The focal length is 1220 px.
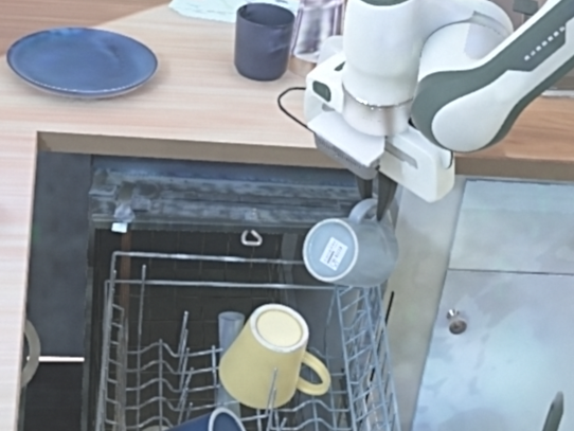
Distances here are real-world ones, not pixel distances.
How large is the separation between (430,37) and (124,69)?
632 millimetres

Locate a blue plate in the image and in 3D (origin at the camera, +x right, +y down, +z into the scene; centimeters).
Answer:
[54, 59], at (-33.0, -22.2, 174.8)

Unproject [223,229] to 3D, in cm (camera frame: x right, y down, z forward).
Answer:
(-8.2, 1.8, 159.2)

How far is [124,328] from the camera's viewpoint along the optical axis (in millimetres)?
1660

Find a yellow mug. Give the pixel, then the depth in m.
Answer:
[241,377], 1.618 m

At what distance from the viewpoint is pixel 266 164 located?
169.1cm

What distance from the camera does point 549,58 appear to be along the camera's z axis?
44.50 inches

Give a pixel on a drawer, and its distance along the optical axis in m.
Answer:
(532,212), 1.742 m

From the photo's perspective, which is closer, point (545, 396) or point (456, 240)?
point (456, 240)

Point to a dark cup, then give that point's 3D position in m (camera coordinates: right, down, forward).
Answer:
[259, 32], at (-0.038, -0.260, 1.727)

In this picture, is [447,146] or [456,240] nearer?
[447,146]

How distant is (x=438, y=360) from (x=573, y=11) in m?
0.88

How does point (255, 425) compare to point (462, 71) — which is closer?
point (462, 71)

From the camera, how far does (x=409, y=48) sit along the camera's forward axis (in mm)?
1238

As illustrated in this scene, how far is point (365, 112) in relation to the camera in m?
1.30

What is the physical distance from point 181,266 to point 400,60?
121.3cm

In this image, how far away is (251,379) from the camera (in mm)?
1612

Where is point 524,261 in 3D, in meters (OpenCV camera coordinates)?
(0.352, 0.068, 1.789)

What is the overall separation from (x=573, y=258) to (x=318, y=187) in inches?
16.39

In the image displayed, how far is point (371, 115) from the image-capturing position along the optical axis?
1.30 m

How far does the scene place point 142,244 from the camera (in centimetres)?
233.6
